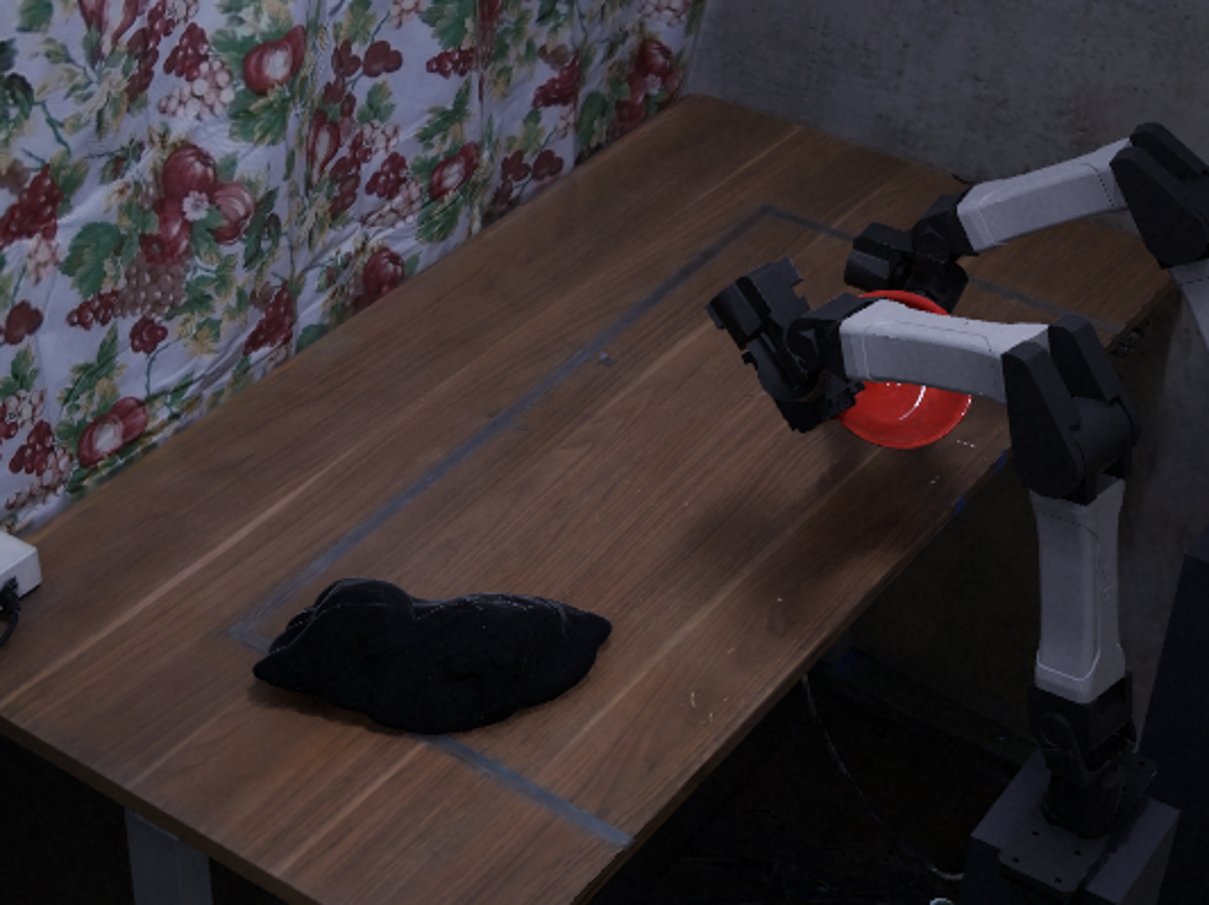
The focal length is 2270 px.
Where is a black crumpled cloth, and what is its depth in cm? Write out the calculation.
Pixel: (506, 638)
Opposite edges: (272, 643), (585, 676)
Size in the image = √((585 − 272)² + (676 − 643)²) = 315 px
Actual size ≈ 29.6 cm
Depth = focal length × actual size ÷ size in the image = 2270 × 29.6 ÷ 315 = 213.3 cm
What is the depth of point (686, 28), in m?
3.056
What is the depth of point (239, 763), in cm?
205.3
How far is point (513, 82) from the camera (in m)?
2.832
